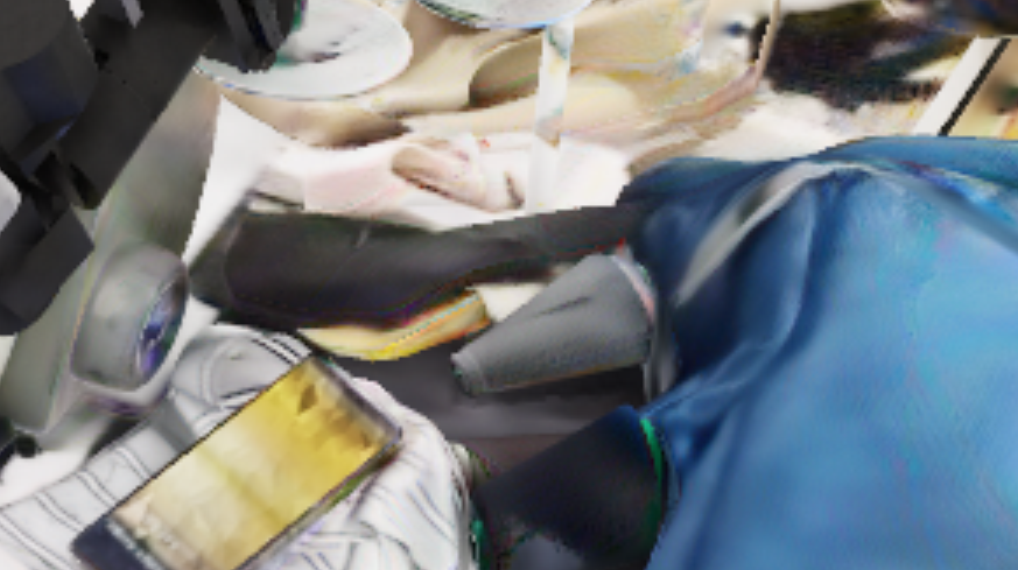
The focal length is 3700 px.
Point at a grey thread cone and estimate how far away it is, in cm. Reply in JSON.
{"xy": [599, 316], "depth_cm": 197.0}
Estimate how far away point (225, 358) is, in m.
1.885
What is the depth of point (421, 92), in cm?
224.1
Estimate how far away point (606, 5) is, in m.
2.323
